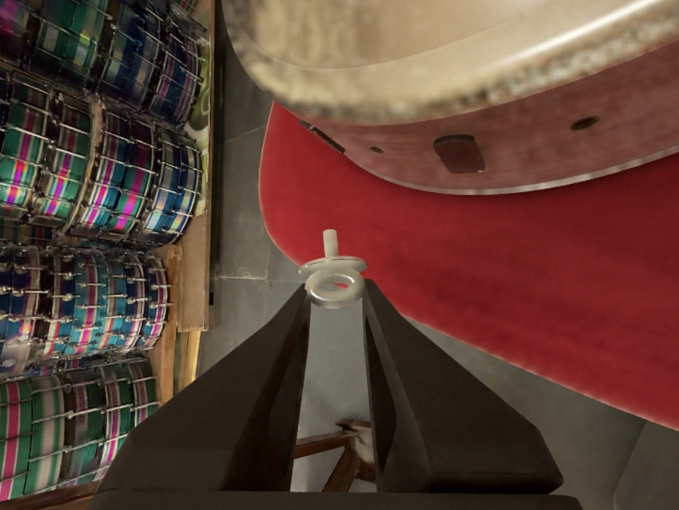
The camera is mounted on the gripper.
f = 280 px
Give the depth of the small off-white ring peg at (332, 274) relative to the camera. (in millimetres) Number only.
107
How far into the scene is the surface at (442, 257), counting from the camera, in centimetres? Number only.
17.7
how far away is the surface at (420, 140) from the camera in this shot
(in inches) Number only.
4.5
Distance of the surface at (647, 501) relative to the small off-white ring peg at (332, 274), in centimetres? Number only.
47.7
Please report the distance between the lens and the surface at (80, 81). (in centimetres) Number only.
98.2
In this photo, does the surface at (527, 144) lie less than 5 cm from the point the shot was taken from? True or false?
false
